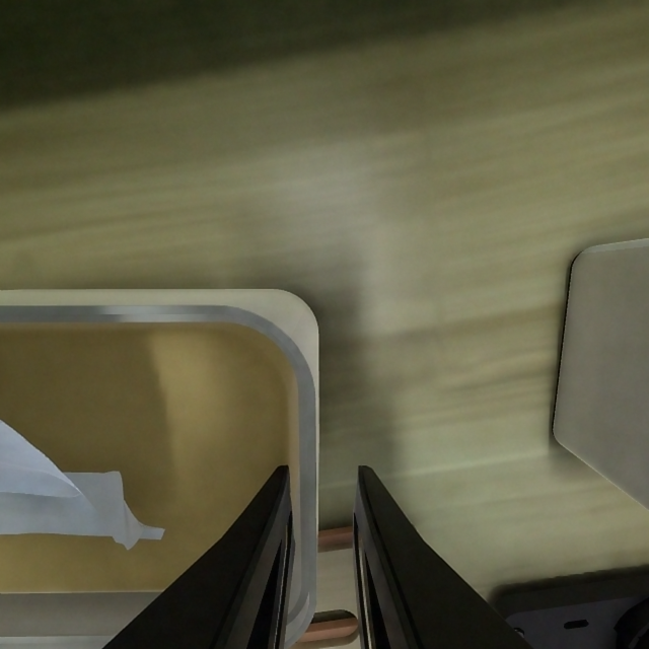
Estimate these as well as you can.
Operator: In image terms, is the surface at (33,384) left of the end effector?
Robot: yes
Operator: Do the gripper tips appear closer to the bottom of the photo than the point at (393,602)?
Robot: no
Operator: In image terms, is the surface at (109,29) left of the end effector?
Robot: yes
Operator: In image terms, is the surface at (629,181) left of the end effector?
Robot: no
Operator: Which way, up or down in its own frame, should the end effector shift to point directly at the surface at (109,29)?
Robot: up
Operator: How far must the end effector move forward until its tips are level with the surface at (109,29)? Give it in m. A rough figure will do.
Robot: about 0.10 metres
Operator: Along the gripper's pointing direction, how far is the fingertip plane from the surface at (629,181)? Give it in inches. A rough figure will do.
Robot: about 4 inches
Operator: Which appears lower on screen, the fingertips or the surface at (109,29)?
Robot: the fingertips
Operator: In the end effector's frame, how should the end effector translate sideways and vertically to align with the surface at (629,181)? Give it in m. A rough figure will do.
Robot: 0.16 metres right, then 0.10 metres up
